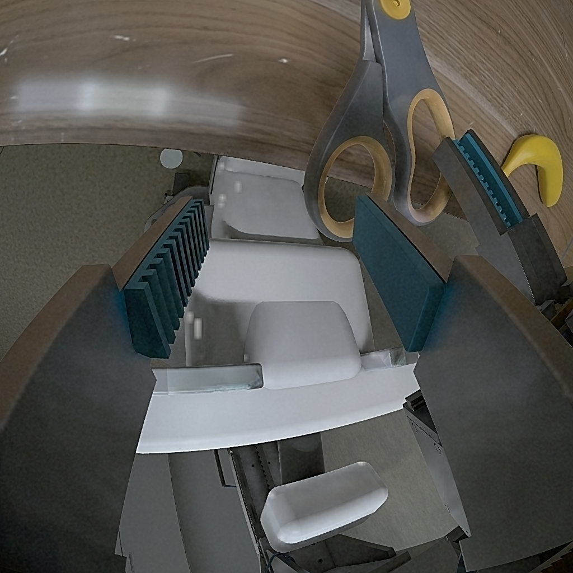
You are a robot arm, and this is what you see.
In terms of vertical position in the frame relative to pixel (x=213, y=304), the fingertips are further up.
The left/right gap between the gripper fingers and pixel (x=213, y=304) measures 9.0 cm left.
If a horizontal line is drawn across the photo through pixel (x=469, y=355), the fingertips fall above it.
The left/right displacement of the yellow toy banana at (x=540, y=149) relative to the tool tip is 26.4 cm right.
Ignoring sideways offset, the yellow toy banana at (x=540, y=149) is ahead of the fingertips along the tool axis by 14.4 cm.
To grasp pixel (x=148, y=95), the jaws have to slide left.
